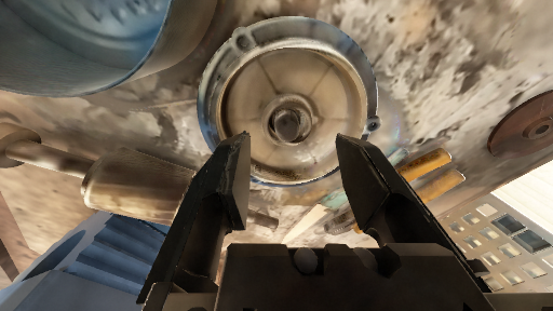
**How far off are the gripper fingertips from the reddish-brown round disc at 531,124? Measure in inches. Just the number.**
7

**How far off are the gripper fingertips from the yellow handled pliers at 436,160? Measure in inches. Just the number.**
5

**How far off are the gripper fingertips from the surface at 105,117? Measure in inches. Just the number.**
5

**How far off are the gripper fingertips from the surface at 68,41? Measure in inches. Just the number.**
5

**How far off are the gripper fingertips from the surface at 494,57? Measure in inches. Just the number.**
5

